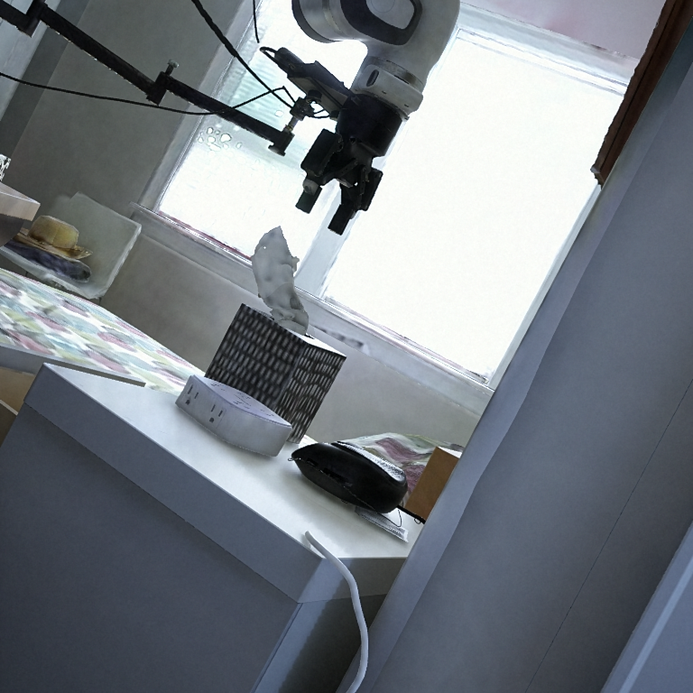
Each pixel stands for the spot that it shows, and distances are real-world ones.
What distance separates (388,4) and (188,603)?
74.7 cm

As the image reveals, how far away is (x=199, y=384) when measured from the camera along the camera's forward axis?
3.563 feet

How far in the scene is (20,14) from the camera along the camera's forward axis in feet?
5.14

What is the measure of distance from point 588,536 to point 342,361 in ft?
1.87

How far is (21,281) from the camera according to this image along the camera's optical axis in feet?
9.88

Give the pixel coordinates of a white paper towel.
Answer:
(277,259)

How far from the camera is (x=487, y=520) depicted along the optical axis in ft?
2.66

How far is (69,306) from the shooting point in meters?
3.06

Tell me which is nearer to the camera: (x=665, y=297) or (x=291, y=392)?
(x=665, y=297)

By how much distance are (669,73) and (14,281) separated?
2504mm

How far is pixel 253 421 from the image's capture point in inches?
41.65

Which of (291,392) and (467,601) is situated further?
(291,392)

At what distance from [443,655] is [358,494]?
28.2 centimetres

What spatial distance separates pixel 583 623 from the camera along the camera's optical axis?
30.12 inches

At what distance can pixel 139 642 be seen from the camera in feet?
2.84

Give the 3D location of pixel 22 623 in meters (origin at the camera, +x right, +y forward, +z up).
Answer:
(-0.303, 0.919, -0.259)

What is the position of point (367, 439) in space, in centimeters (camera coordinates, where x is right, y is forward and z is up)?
(3.7, 173.5, -16.5)

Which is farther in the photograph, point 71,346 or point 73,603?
point 71,346

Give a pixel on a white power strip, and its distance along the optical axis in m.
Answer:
(211, 403), 1.066 m
